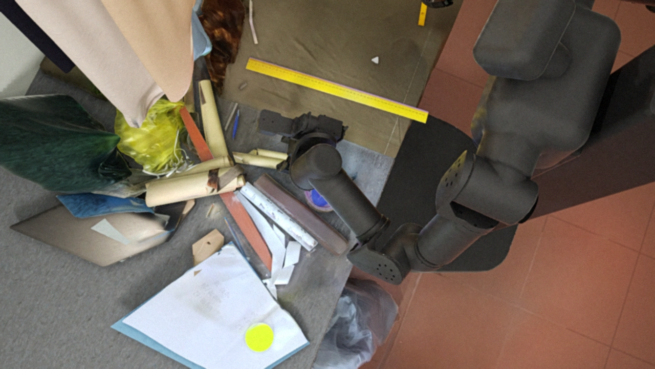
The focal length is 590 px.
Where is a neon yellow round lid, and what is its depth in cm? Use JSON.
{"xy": [262, 333], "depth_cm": 144.5}
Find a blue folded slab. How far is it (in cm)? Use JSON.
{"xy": [101, 203], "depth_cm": 145.1}
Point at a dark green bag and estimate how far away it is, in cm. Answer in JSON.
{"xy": [55, 163], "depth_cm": 136.6}
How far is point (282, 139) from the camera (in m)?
1.507
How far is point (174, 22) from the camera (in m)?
1.039
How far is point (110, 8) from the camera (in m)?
0.839
